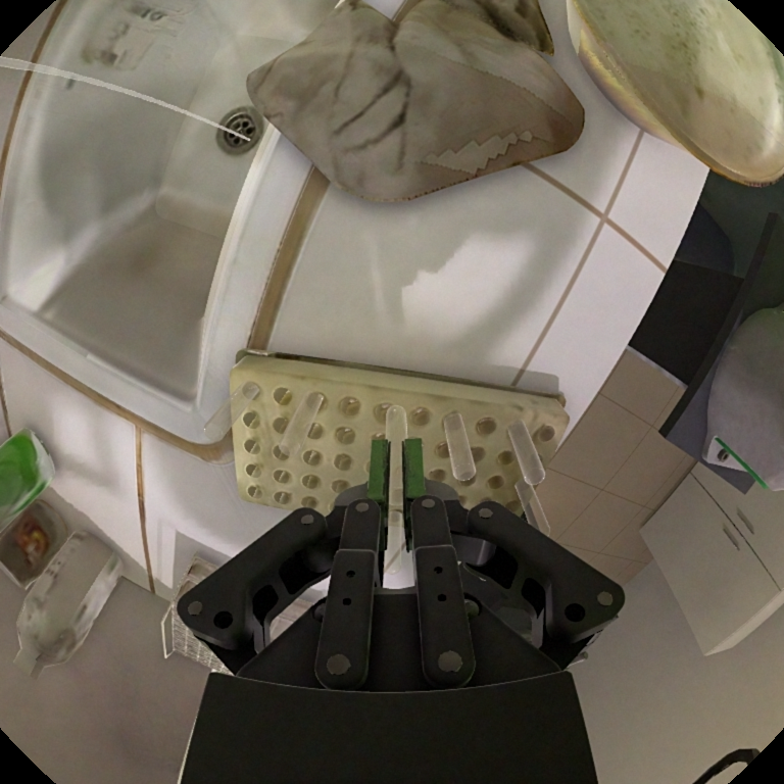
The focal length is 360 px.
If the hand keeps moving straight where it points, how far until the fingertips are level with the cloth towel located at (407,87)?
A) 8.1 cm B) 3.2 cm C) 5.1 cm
C) 5.1 cm
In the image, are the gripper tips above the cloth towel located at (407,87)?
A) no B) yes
A) no
